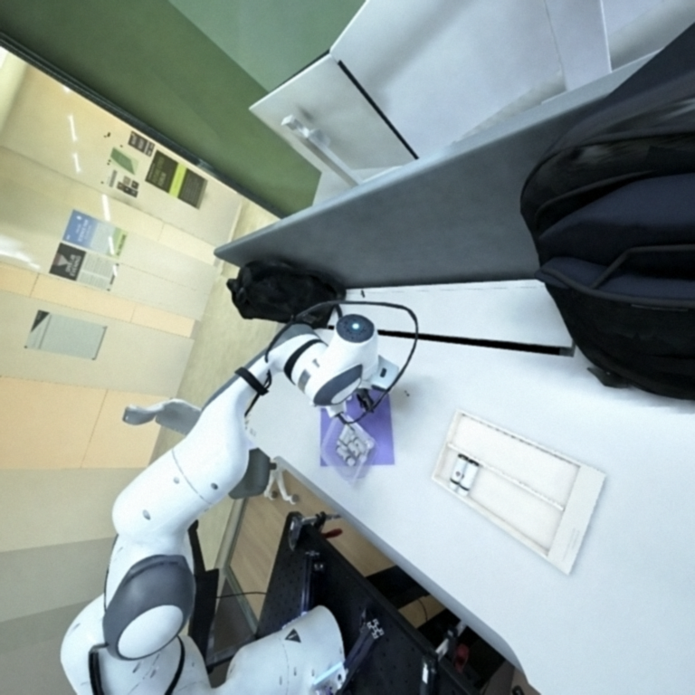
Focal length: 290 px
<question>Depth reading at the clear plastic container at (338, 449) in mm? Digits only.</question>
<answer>904</answer>
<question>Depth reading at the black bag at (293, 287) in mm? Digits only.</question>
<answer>1027</answer>
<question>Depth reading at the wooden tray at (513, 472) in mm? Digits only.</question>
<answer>614</answer>
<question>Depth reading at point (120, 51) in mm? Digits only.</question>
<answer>1367</answer>
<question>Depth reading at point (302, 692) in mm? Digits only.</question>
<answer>629</answer>
